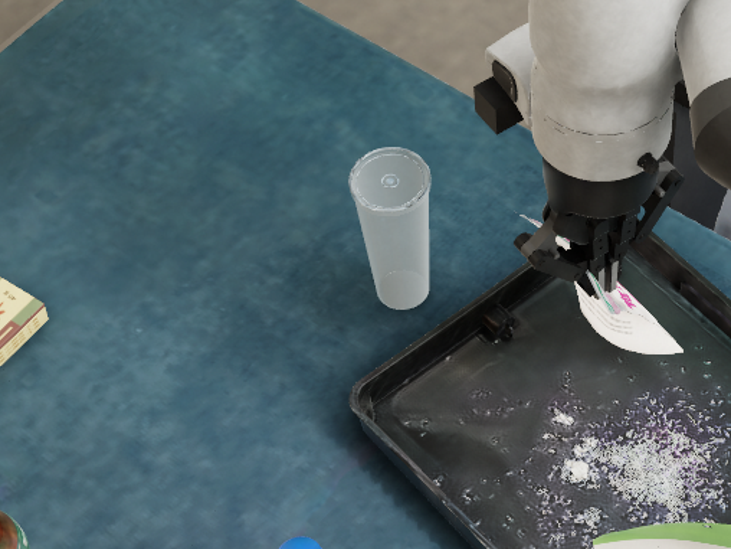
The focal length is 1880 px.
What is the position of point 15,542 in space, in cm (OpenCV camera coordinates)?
(-22.2, 16.9, 119.8)

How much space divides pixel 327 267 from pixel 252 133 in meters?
0.159

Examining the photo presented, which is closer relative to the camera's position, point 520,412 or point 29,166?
point 520,412

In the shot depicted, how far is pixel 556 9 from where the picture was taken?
1.057 meters

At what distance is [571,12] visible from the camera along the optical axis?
3.445ft

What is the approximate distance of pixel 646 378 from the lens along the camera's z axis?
142.4 cm

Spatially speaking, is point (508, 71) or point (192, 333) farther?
point (192, 333)

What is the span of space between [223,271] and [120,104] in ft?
0.687

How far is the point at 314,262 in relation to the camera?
1519 millimetres

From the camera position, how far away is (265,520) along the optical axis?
138.7 cm

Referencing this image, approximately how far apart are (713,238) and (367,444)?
0.328m

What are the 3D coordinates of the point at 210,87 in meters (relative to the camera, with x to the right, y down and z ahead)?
(-0.135, -0.163, 1.639)

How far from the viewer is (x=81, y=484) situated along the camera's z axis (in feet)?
4.653

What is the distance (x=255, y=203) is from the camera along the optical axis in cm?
156.0

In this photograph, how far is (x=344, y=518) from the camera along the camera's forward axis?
1.383m

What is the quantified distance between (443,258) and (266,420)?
199 millimetres

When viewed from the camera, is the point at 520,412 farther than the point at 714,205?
No

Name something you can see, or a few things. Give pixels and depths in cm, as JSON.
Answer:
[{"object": "clear plastic cup", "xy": [402, 235], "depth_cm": 139.3}]
